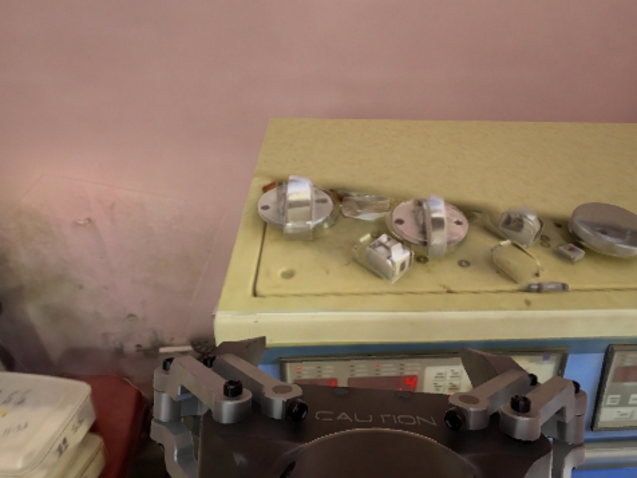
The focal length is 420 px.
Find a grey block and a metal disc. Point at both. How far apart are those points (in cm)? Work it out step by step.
Grey block: at (521, 220), depth ≈ 42.4 cm
Metal disc: at (629, 234), depth ≈ 40.6 cm
Offset in the image plane ≈ 9.8 cm
Depth offset = 42.4 − 40.6 = 1.8 cm
Straight-line distance = √(offset in the image plane² + depth offset²) = √(9.8² + 1.8²) = 10.0 cm
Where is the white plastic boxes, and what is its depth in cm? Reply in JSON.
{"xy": [11, 431], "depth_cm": 75.7}
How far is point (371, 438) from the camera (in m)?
0.08
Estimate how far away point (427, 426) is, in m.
0.11
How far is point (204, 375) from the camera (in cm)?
12.4
